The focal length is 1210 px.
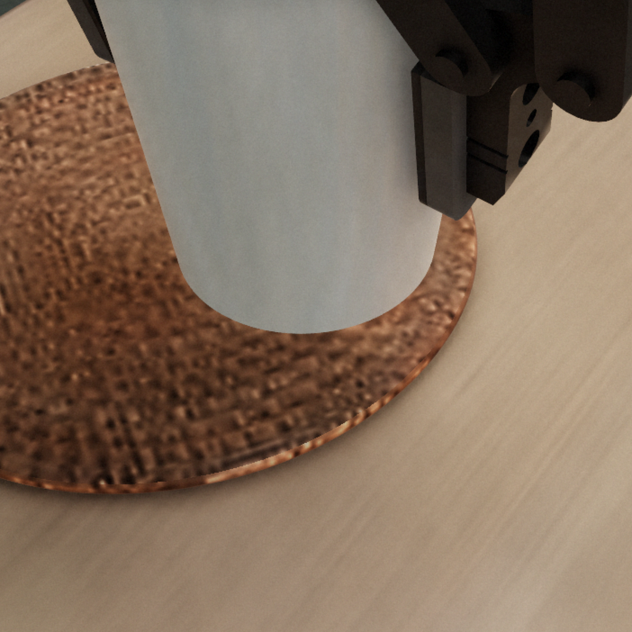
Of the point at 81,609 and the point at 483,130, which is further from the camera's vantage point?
the point at 81,609

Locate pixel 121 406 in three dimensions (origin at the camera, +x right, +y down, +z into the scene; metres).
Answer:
(-0.043, 0.020, 0.267)

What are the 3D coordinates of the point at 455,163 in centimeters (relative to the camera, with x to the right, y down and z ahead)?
(2.1, -2.3, 18.4)

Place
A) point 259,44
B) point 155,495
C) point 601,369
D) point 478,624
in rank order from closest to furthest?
point 259,44 < point 478,624 < point 155,495 < point 601,369

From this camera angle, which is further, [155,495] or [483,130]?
[155,495]

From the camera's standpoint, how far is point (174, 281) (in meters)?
0.29

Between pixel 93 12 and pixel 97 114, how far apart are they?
4.99 inches

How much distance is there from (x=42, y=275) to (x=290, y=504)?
90 mm

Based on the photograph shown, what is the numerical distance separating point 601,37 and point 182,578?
0.15m

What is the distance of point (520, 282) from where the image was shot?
0.978 feet

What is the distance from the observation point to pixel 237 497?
0.26m

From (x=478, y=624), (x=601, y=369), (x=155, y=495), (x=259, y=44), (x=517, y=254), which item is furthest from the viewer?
(x=517, y=254)

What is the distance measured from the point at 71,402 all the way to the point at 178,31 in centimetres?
11.8

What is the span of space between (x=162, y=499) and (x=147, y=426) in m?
0.02

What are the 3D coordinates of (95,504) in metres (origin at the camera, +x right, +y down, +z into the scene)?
(-0.047, 0.040, 0.255)

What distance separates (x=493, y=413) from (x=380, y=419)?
25 millimetres

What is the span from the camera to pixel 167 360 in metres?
0.28

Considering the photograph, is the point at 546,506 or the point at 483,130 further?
the point at 546,506

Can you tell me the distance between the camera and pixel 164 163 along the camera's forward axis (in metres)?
0.20

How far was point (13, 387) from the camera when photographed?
10.69 inches

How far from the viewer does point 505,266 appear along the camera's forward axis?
0.991ft

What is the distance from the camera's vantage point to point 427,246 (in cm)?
22.5

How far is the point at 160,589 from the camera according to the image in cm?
24.1
